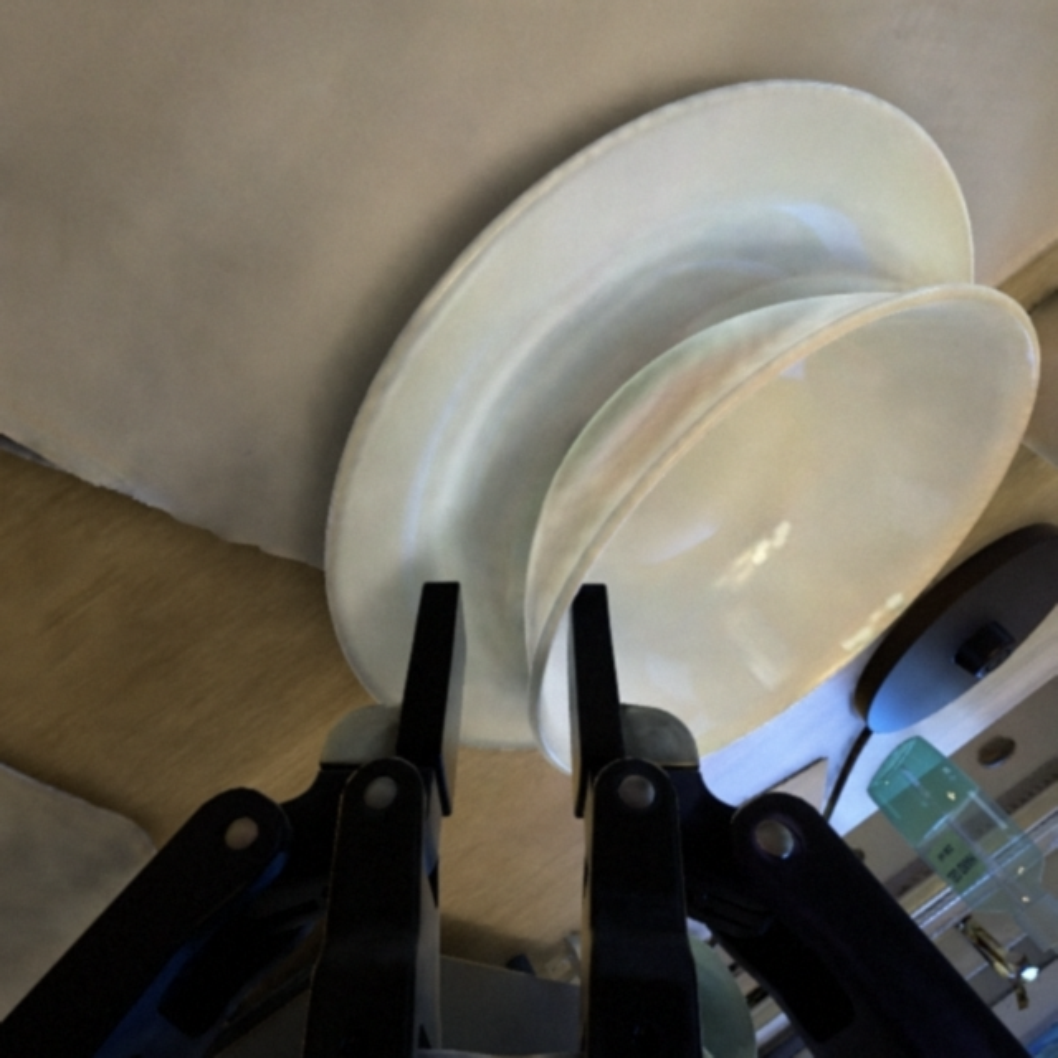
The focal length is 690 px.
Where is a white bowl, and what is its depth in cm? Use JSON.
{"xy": [733, 493], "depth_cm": 19.9}
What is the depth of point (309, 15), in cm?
9.5
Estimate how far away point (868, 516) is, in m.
0.201
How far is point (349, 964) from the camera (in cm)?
7.8
